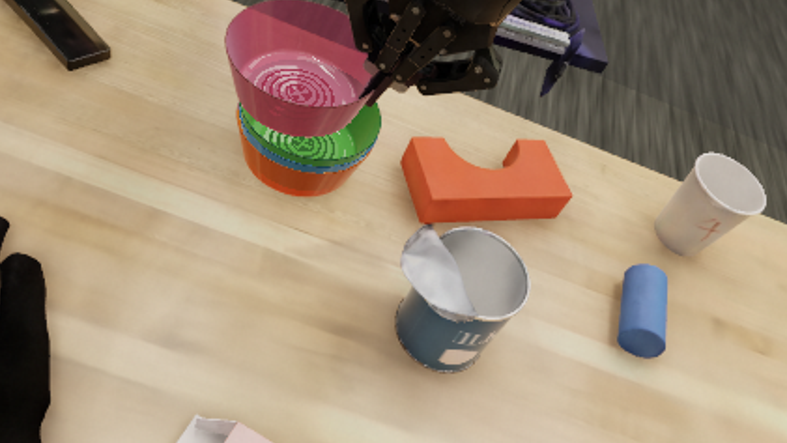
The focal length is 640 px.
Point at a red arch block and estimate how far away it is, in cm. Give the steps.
Position in the image: (526, 165)
Edges: (405, 180), (562, 174)
Apparent size = √((562 − 405)² + (180 − 174)²) = 157 px
Actual size ≈ 15.7 cm
Depth = focal length × actual size ÷ apparent size = 640 × 15.7 ÷ 157 = 64.0 cm
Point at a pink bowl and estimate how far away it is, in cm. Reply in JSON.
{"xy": [273, 66], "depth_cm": 53.0}
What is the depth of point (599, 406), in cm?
52.0
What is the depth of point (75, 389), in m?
0.402
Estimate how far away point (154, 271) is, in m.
0.470
